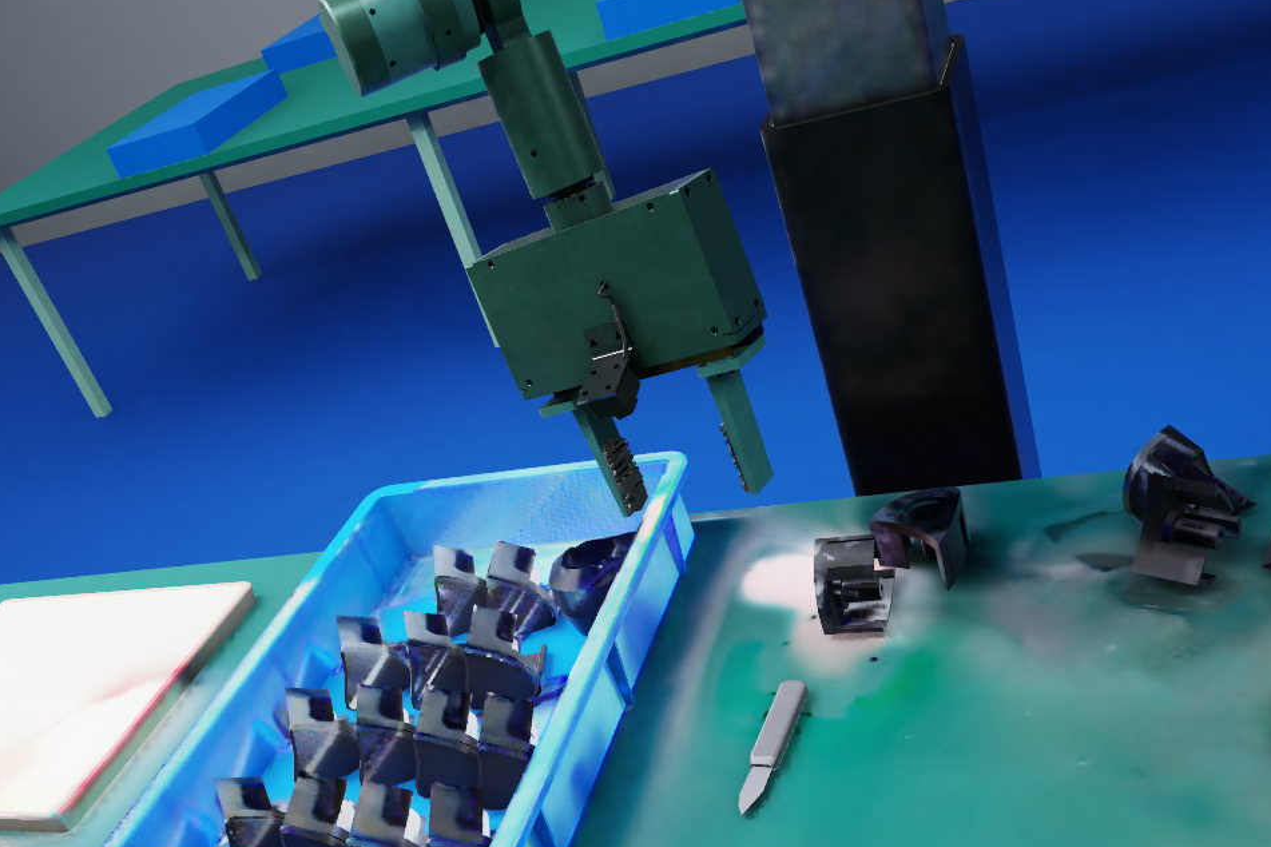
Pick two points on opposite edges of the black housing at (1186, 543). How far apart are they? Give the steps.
True size ≈ 6.3 cm
Edge pixels: (1179, 582), (1198, 481)
Size in pixels = sqrt((1198 - 1179)^2 + (582 - 481)^2) = 103 px
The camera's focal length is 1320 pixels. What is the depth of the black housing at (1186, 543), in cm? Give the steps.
Distance from the camera = focal length * true size / size in pixels = 1320 * 6.3 / 103 = 80.7 cm
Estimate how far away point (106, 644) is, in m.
1.22
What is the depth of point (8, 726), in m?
1.16
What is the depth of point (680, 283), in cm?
70.1
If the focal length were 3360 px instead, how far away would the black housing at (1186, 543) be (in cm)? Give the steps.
Distance from the camera = focal length * true size / size in pixels = 3360 * 6.3 / 103 = 205.5 cm
